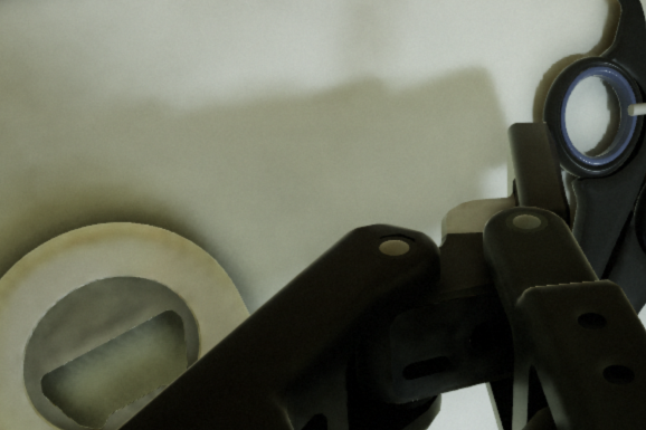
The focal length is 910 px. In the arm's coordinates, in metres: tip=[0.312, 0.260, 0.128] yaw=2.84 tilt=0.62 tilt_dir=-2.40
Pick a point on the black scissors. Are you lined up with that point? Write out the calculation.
Black scissors: pixel (611, 222)
Where the gripper would land if lowered vertically: (513, 182)
Offset right in the picture ≈ 0.022 m
Offset up in the picture ≈ -0.010 m
Picture right, in the arm's axes = (cos(yaw), sin(yaw)) = (cos(2.84), sin(2.84)) = (-0.955, 0.297)
Picture up, in the arm's axes = (-sin(yaw), cos(yaw)) = (-0.297, -0.955)
Move = offset right · picture right + offset up · picture up = 0.022 · (-0.955, 0.297) + (-0.010) · (-0.297, -0.955) = (-0.018, 0.016) m
New position = tip + move = (0.312, 0.260) + (-0.018, 0.016) = (0.294, 0.276) m
Distance to move = √((-0.018)² + 0.016²) = 0.024 m
Lined up (within 0.02 m)? 0.024 ≥ 0.02, so no
